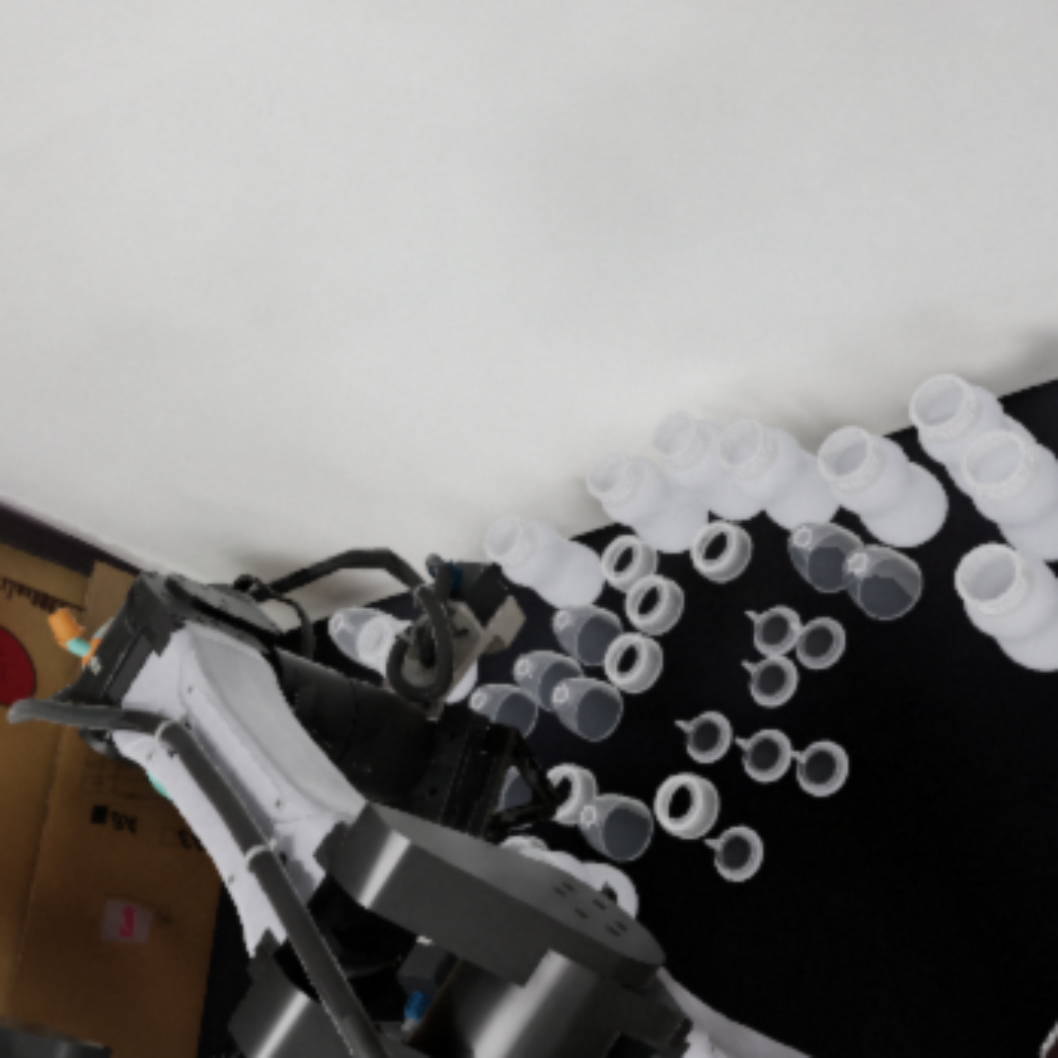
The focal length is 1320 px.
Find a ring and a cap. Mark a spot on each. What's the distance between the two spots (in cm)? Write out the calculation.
Ring: at (685, 825), depth ~ 88.5 cm
Cap: at (624, 825), depth ~ 90.7 cm
Offset in the image plane ~ 3.9 cm
Depth offset = 90.7 - 88.5 = 2.2 cm
Distance = sqrt(offset in the image plane**2 + depth offset**2) = sqrt(3.9**2 + 2.2**2) = 4.5 cm
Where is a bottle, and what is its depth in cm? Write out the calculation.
Pixel: (1032, 518)
Edge pixels: (997, 524), (1057, 463)
Apparent size = sqrt((1057 - 997)**2 + (524 - 463)**2) = 86 px
Real size ~ 4.6 cm
Depth = focal length * real size / apparent size = 1320 * 4.6 / 86 = 70.6 cm
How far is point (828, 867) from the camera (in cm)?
82.7
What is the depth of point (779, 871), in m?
0.85
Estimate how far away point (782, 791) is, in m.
0.87
